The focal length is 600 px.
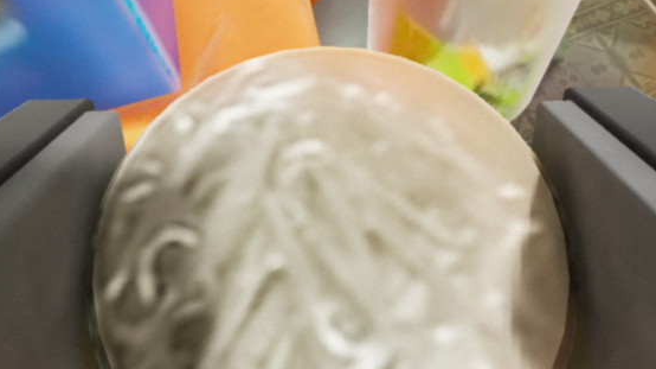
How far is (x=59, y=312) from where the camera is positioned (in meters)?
0.05

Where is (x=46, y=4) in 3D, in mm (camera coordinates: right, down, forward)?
(-69, -44, 144)

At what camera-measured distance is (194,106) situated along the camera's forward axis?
5.8 centimetres

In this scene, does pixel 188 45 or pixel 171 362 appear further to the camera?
pixel 188 45

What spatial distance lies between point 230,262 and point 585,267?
0.096 ft

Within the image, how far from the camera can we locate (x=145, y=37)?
6.47 inches

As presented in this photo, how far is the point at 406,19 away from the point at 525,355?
15.9 centimetres

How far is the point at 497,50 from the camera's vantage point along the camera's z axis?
0.617 feet

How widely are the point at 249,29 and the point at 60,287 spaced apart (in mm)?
175

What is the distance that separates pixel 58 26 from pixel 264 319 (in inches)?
5.20

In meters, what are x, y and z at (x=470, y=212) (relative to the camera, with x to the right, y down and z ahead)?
(0.012, 0.002, 0.052)

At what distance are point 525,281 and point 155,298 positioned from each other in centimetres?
3.0

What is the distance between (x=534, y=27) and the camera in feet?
0.60

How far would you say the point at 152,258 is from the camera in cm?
5.1

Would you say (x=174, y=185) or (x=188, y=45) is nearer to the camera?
(x=174, y=185)

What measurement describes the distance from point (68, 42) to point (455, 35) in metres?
0.11

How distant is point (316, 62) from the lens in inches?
2.36

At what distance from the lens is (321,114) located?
5.7 cm

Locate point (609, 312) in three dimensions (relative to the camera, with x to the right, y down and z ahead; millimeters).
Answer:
(21, 9, 45)

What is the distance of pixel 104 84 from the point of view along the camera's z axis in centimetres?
17.7

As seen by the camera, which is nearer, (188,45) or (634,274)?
(634,274)
